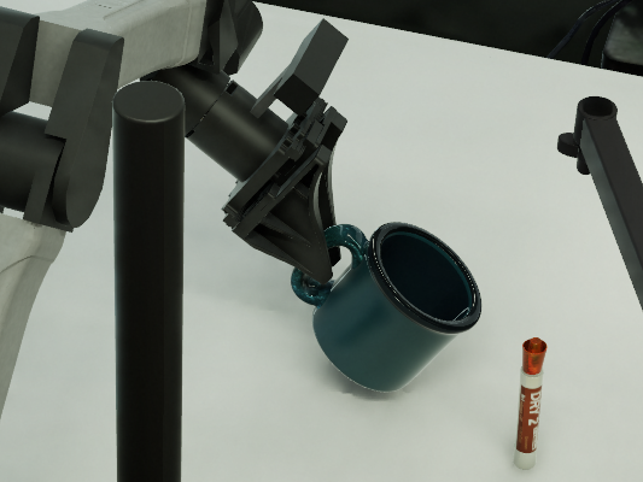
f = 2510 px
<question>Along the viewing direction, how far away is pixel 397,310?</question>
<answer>Roughly 188 centimeters</answer>
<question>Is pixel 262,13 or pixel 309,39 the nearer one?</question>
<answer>Pixel 309,39</answer>
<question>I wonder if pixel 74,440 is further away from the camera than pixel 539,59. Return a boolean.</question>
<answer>False</answer>
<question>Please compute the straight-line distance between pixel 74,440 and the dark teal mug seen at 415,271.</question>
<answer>Roughly 30 centimeters</answer>
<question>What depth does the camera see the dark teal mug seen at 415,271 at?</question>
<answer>Roughly 197 centimeters</answer>
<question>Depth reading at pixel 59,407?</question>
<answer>Roughly 194 centimeters</answer>
